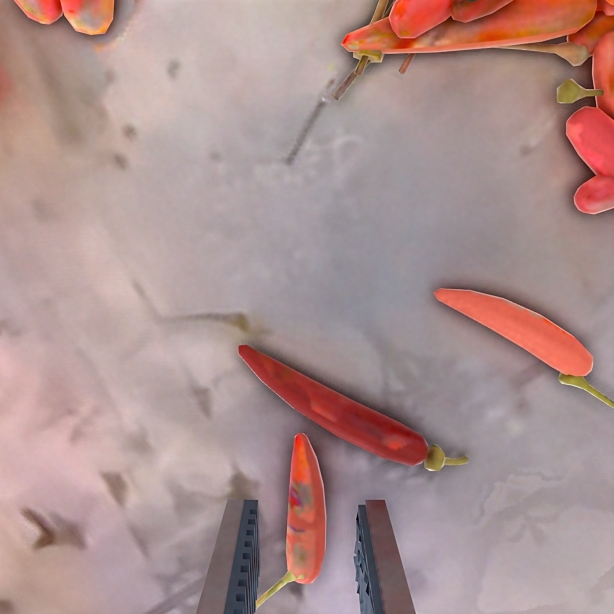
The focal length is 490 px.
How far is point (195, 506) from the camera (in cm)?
16.4
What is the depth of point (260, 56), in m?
0.132
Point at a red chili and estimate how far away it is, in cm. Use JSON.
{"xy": [302, 545], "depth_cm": 15.2}
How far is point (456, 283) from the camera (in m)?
0.147
